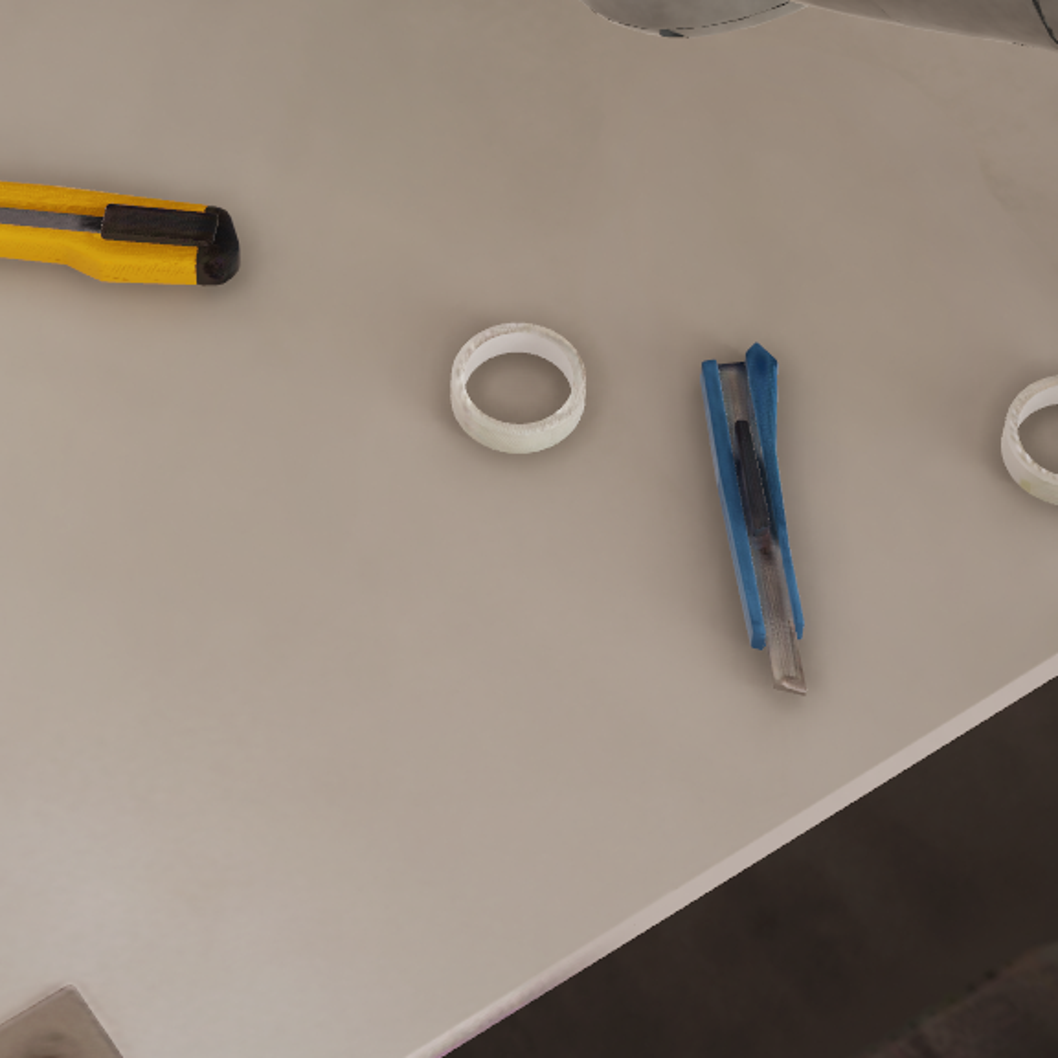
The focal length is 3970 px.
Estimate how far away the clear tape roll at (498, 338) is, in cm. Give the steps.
Actual size ≈ 4.5 cm
Edge pixels: (451, 388), (585, 388)
Apparent size = 585 - 451 = 134 px
Distance from the camera = focal length × actual size / apparent size = 3970 × 4.5 / 134 = 133.3 cm
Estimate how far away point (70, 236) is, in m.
1.364
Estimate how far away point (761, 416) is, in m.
1.324
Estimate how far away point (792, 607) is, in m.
1.286
